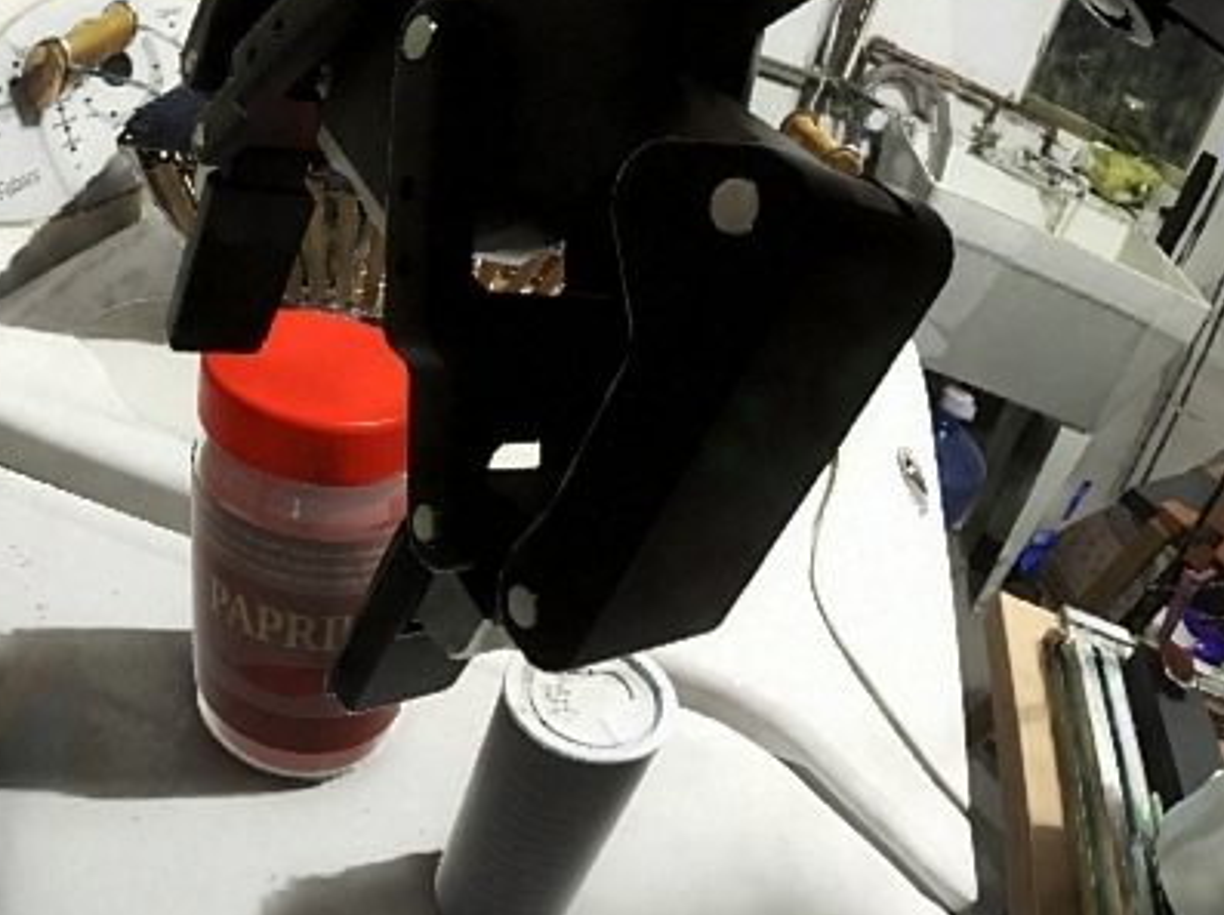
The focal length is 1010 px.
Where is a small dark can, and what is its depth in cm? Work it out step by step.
Pixel: (528, 777)
Endpoints: (472, 768), (619, 818)
Apparent span = √((619 - 472)² + (818 - 768)²) = 155 px
Actual span ≈ 3.8 cm
Distance from the camera = focal length × actual span / apparent span = 1010 × 3.8 / 155 = 24.8 cm
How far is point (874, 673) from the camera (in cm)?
47.1
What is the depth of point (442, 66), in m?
0.10
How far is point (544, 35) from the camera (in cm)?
9.6
